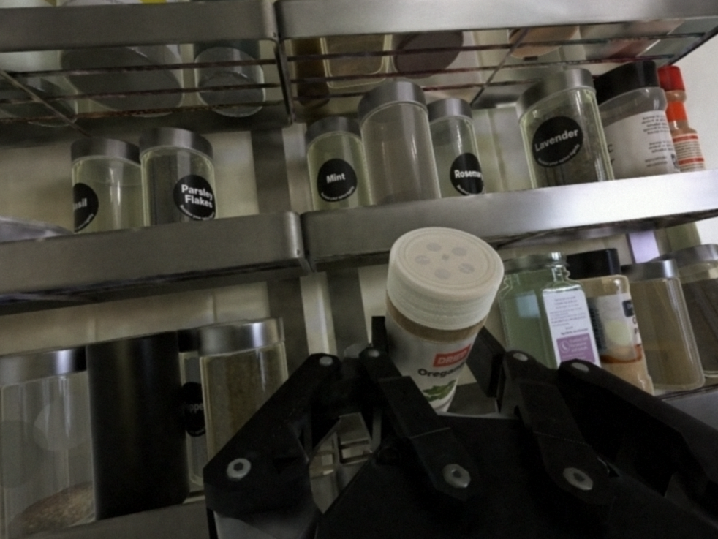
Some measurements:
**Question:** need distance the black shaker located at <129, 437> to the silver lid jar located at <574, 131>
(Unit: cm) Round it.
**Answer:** 30cm

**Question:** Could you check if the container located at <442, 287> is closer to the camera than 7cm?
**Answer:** No

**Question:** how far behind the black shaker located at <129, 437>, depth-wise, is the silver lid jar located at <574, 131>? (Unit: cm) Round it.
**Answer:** 4cm

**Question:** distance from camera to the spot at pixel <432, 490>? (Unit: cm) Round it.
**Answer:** 6cm

